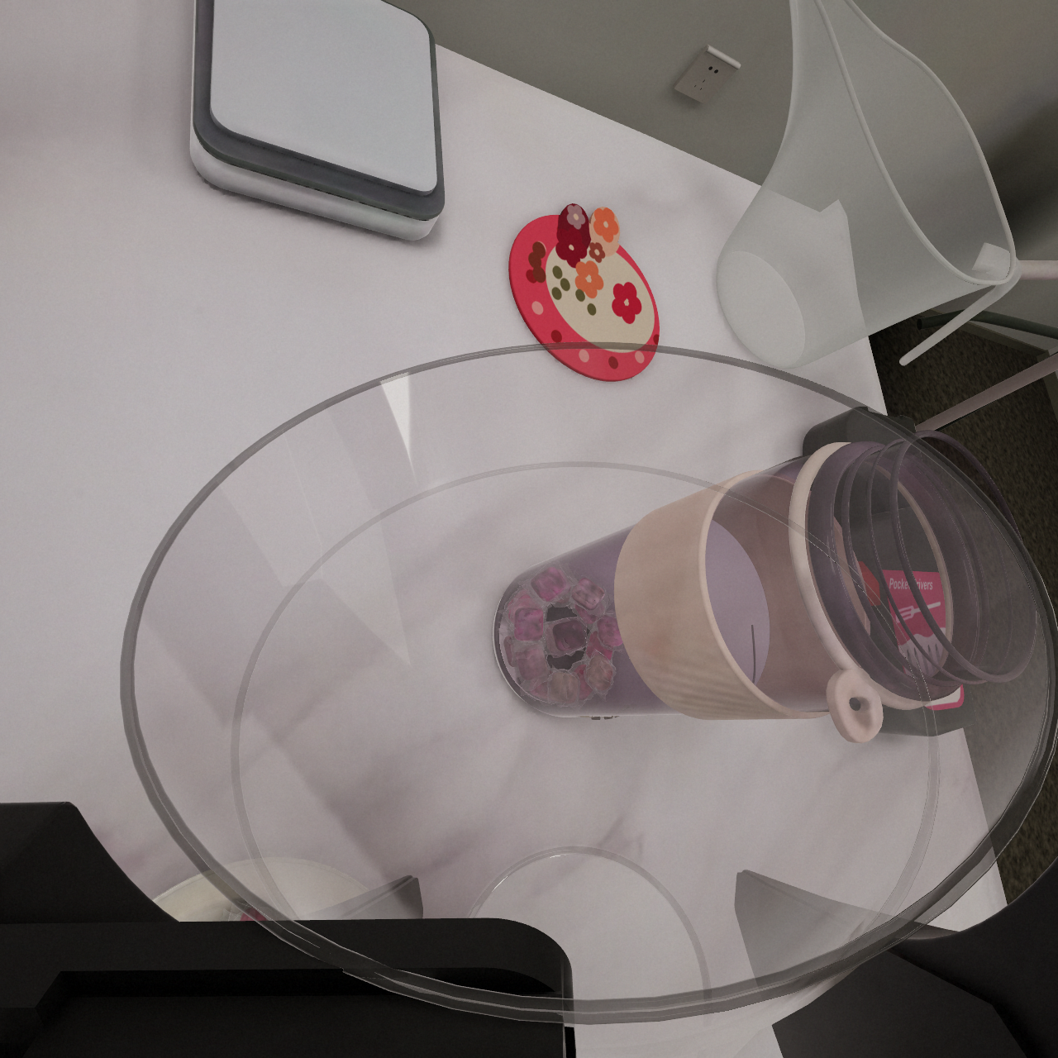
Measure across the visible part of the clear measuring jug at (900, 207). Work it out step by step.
Physical size ≈ 16.0 cm
Opposite edges: (769, 171), (1012, 238)
Size in pixels = √((1012 - 769)² + (238 - 171)²) = 252 px
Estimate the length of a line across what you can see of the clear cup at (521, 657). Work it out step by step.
Physical size ≈ 8.2 cm
Opposite edges: (167, 532), (1016, 833)
Size in pixels = √((1016 - 167)² + (833 - 532)²) = 901 px
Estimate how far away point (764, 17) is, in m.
1.262
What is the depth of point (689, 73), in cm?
134.9
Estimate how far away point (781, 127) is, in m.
1.531
